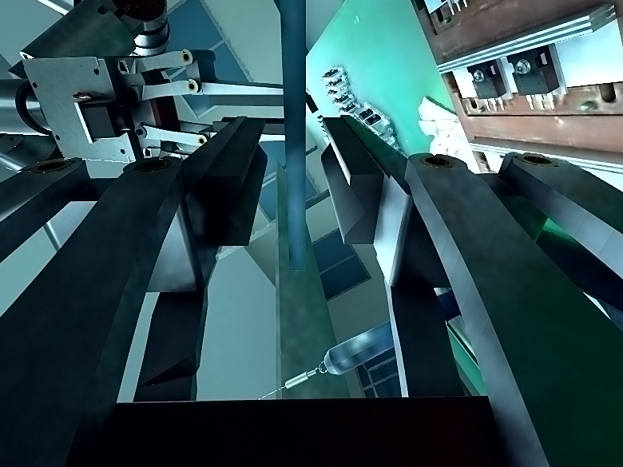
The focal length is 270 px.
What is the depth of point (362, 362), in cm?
40.5
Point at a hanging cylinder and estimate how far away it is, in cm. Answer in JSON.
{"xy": [336, 355], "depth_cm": 41.3}
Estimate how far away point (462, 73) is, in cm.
17.1
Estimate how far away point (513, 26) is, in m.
0.122
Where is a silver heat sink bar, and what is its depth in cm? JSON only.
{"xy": [575, 48], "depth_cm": 10.5}
